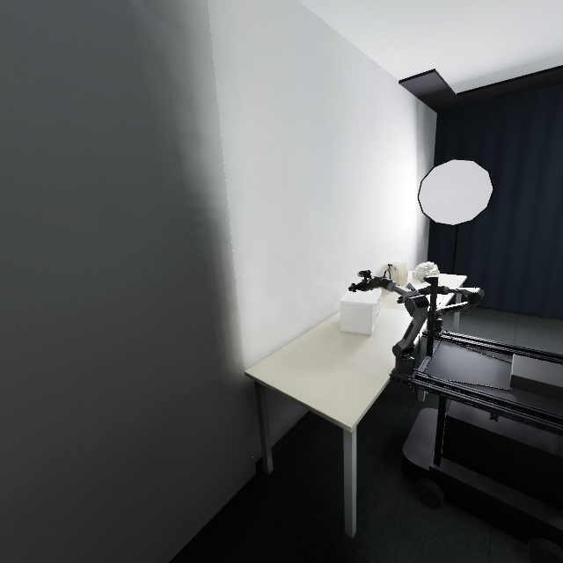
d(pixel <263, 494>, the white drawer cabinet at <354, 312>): 4.2 feet
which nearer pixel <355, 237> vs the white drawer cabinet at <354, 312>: the white drawer cabinet at <354, 312>
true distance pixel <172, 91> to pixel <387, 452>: 7.8 feet
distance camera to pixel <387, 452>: 6.3 feet
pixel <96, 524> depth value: 3.7 feet
